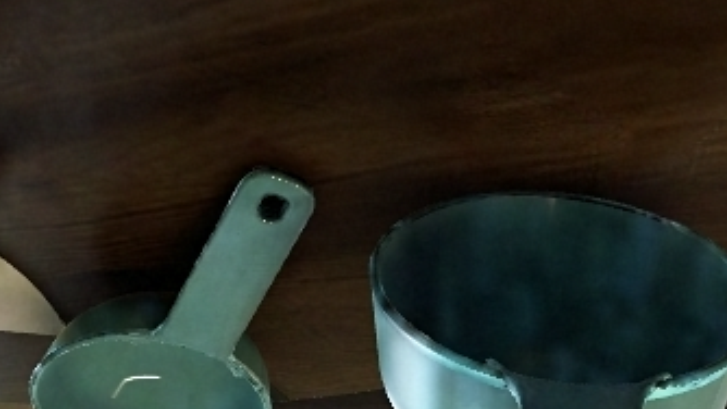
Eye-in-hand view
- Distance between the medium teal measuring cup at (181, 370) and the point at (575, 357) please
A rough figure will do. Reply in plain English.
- Straight line: 17 cm.
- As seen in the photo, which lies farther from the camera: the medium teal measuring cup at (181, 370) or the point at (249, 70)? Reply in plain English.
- The medium teal measuring cup at (181, 370) is the more distant one.
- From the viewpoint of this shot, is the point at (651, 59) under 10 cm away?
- no
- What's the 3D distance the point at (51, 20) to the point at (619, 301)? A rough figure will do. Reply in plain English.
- Around 17 cm, point to point.
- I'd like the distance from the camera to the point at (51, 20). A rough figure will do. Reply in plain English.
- I'd say 23 cm.
